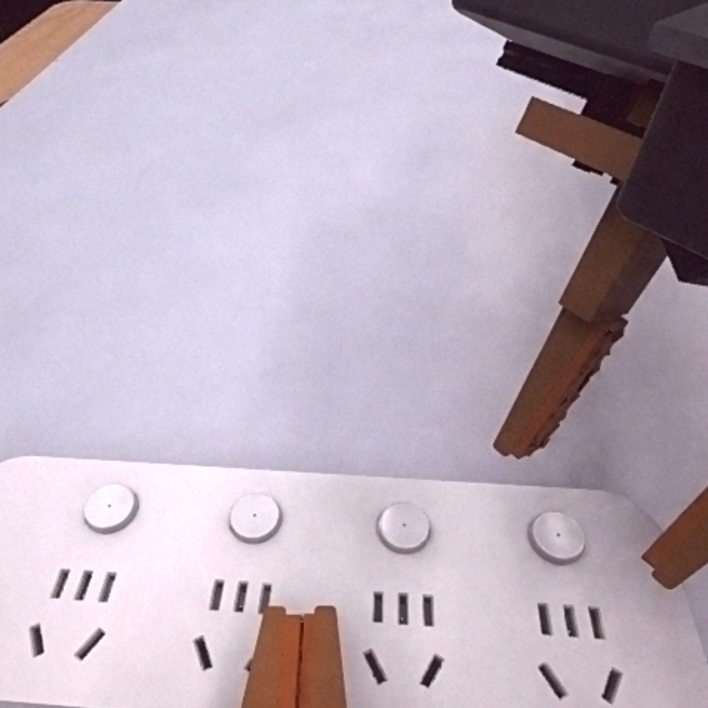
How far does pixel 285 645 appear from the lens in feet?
0.321

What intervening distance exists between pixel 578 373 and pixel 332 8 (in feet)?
1.756

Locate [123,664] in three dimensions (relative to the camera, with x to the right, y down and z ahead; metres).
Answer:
(-0.056, 0.075, 0.126)

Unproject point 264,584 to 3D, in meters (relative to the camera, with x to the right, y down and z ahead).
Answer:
(-0.024, 0.061, 0.141)

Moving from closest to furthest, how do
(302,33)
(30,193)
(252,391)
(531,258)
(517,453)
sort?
1. (517,453)
2. (252,391)
3. (531,258)
4. (30,193)
5. (302,33)

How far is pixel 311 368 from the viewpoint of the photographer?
0.234 meters

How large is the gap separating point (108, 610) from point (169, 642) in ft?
0.061

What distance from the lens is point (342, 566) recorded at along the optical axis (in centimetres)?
14.5

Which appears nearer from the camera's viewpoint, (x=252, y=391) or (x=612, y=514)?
(x=612, y=514)

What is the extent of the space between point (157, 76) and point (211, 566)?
40.7 centimetres

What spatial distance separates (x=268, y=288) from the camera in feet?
0.880

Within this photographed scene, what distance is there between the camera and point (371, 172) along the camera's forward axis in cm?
34.2

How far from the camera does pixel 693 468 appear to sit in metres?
0.204

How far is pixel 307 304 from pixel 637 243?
178mm

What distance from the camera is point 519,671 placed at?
0.420 ft

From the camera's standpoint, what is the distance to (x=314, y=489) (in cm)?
16.0

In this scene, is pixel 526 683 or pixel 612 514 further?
pixel 612 514

